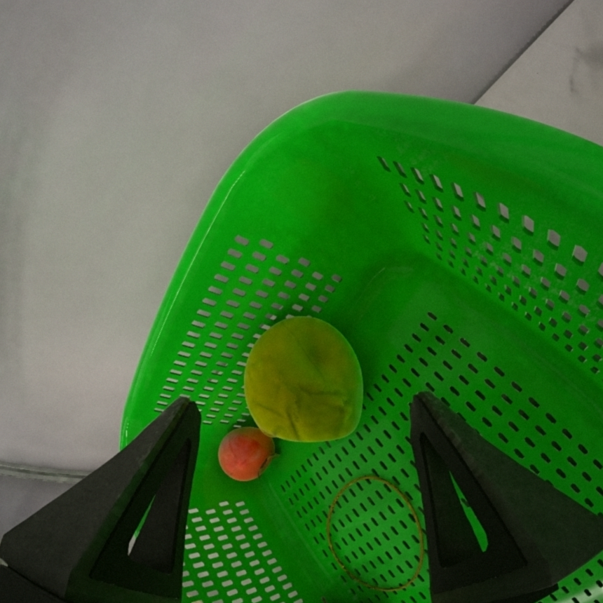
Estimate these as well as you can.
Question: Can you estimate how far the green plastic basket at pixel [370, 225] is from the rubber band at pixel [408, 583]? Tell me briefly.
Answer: I get 19.8cm.

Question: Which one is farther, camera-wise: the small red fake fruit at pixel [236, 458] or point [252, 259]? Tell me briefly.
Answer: The small red fake fruit at pixel [236, 458] is the more distant one.

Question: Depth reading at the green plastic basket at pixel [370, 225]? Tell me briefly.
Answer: Estimated at 14.4cm.

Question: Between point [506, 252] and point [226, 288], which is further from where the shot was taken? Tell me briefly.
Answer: Farther: point [226, 288]

